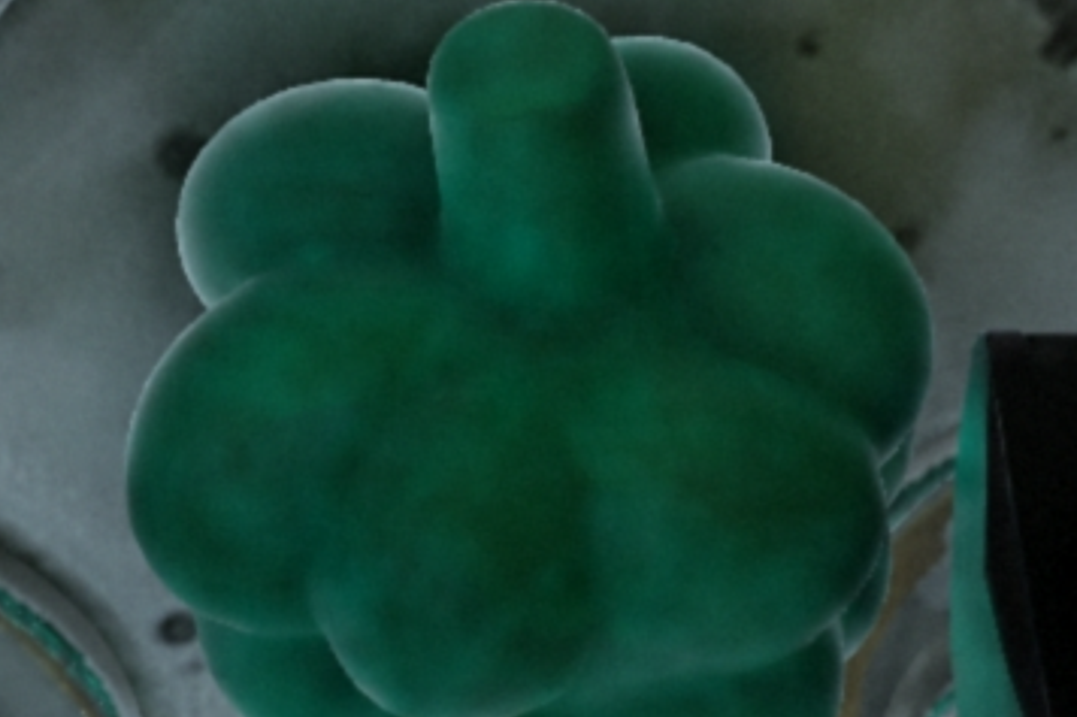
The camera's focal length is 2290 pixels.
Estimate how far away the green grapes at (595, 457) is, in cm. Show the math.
True size ≈ 3.6 cm
Edge pixels: (154, 366), (885, 517)
Size in the image = √((885 - 154)² + (517 - 366)²) = 746 px
Depth = focal length · true size / size in the image = 2290 · 3.6 / 746 = 11.1 cm
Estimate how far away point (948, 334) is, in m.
0.154
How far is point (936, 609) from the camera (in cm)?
16.1
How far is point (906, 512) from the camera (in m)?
0.157
